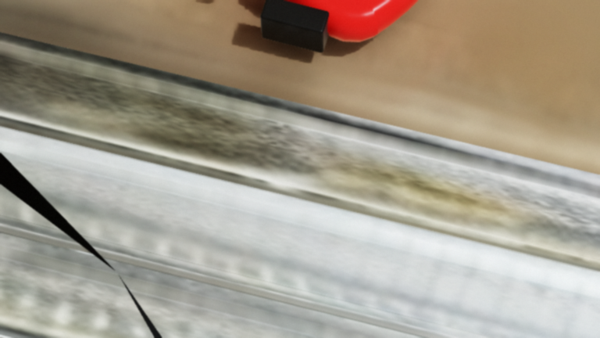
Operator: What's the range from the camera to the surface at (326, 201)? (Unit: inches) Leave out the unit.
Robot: 17.8
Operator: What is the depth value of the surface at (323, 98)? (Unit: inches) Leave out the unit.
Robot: 18.7
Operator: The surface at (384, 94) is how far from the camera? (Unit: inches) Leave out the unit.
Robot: 18.7
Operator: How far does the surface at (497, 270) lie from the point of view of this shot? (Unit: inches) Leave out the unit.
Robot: 17.3
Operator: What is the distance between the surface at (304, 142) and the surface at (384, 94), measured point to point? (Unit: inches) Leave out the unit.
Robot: 1.2
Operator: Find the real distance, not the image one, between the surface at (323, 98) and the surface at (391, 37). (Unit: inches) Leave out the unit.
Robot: 1.1
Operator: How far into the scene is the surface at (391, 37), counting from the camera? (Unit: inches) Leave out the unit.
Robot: 19.0
